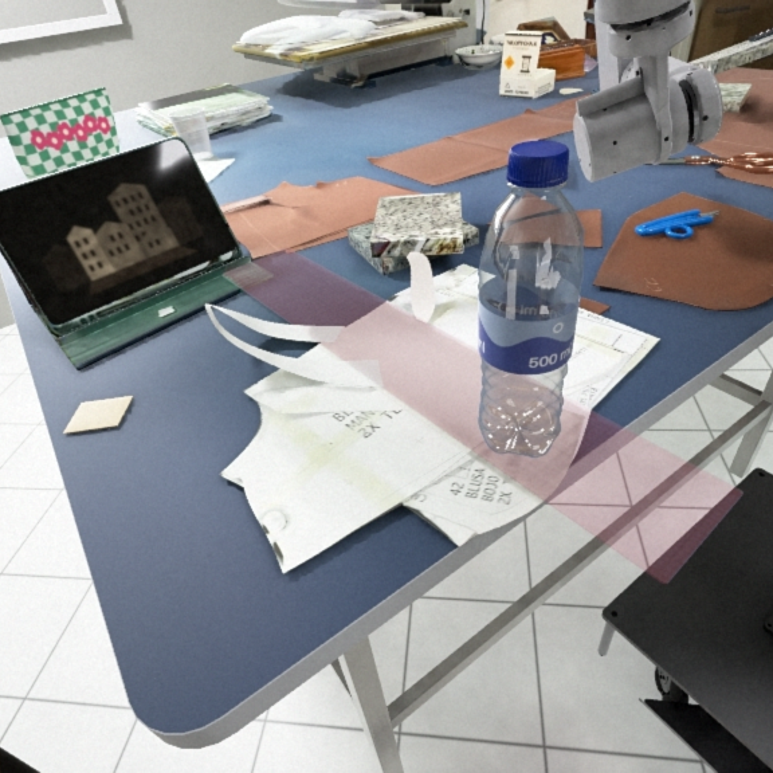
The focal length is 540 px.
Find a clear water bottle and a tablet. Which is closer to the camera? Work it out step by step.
Clear water bottle: pixel (528, 342), depth ≈ 33.4 cm
Tablet: pixel (108, 222), depth ≈ 64.8 cm
Compare the depths: 33.4 < 64.8
Closer to the camera: clear water bottle
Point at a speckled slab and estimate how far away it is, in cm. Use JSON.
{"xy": [714, 62], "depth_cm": 87.0}
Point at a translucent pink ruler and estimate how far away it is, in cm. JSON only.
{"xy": [678, 502], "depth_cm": 36.8}
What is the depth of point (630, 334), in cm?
52.5
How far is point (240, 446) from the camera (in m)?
0.462
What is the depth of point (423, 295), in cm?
59.4
